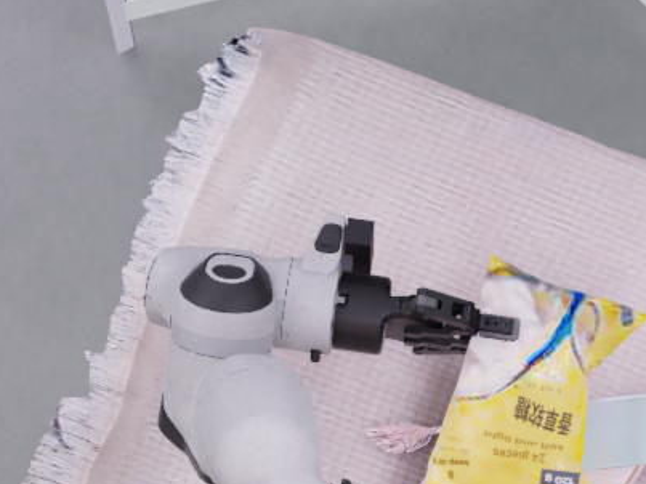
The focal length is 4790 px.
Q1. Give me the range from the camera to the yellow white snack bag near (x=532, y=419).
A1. 14.7 ft

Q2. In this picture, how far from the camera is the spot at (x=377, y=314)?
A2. 14.7 ft

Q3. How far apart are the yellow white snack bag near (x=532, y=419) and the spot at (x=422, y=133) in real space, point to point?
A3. 1.3 ft

